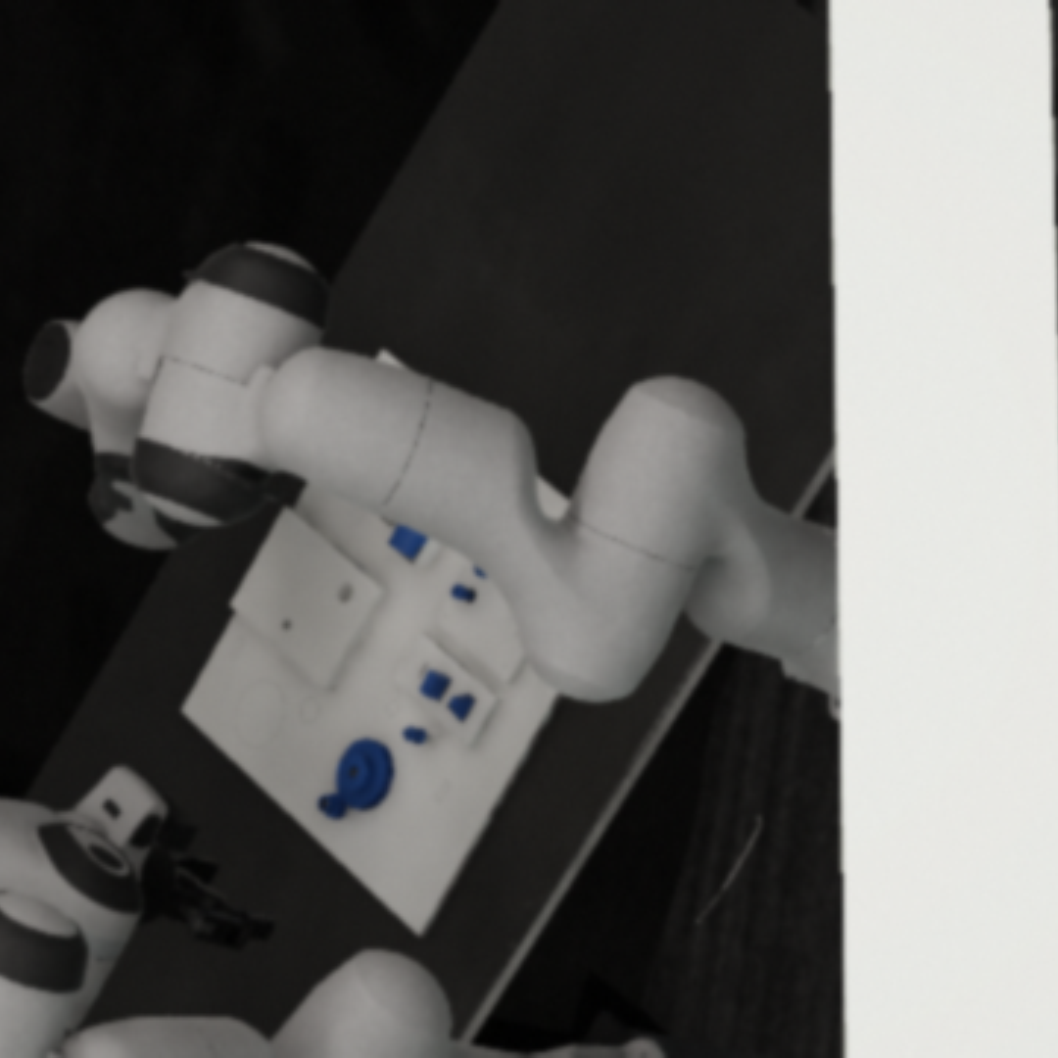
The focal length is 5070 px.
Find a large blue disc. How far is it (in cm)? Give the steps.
Pixel: (368, 753)
Edges: (364, 738), (364, 810)
Span in the image = 810 - 738 = 72 px
Actual span ≈ 6.4 cm
Depth = focal length · actual span / span in the image = 5070 · 6.4 / 72 = 450.7 cm
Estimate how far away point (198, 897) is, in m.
4.28
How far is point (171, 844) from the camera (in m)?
4.21
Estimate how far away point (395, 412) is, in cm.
375.1
